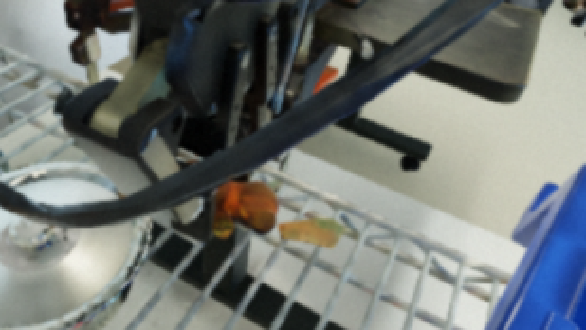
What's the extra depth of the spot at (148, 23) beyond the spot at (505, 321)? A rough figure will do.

roughly 5 centimetres

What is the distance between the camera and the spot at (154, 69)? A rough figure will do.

roughly 13 centimetres

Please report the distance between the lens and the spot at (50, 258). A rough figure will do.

roughly 18 centimetres

